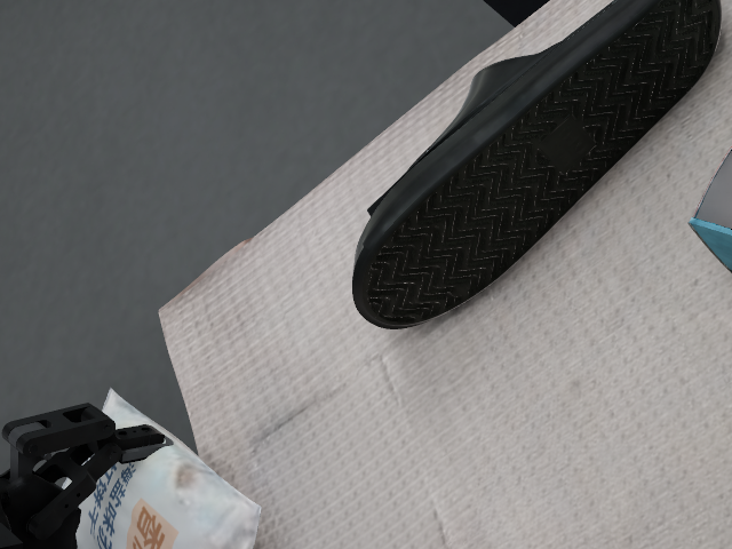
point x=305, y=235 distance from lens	109.3 cm.
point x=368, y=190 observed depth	107.2 cm.
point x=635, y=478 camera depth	87.5 cm.
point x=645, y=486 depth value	86.9 cm.
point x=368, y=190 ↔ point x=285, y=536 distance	23.4 cm.
